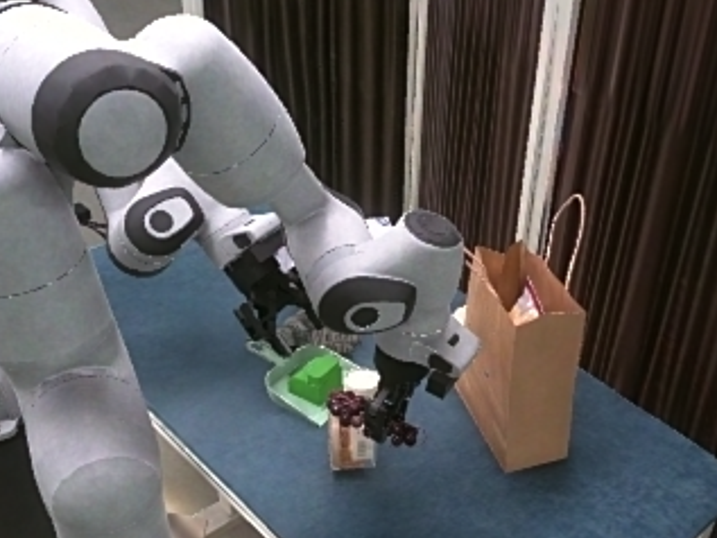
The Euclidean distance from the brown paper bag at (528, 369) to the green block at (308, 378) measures 36 centimeters.
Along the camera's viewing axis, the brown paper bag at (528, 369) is 128 centimeters out.
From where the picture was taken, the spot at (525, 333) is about 124 centimeters away.
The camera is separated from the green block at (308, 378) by 147 centimeters.
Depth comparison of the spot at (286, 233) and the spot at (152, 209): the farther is the spot at (152, 209).
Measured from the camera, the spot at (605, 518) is 129 centimeters away.
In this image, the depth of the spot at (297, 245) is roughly 111 centimeters.
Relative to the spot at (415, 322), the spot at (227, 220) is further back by 33 centimeters.
